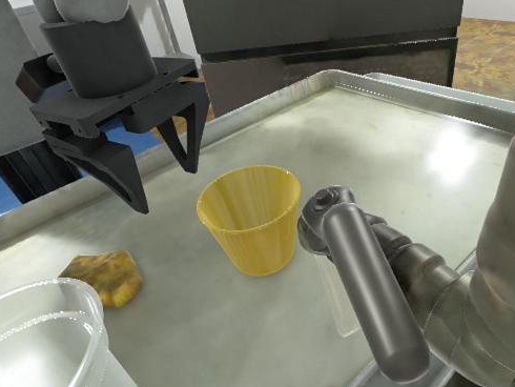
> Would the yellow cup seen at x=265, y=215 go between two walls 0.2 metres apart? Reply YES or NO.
YES.
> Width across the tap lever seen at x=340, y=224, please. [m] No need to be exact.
Approx. 0.01 metres.
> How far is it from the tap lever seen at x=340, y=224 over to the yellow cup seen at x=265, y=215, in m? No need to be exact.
Approx. 0.27 metres.
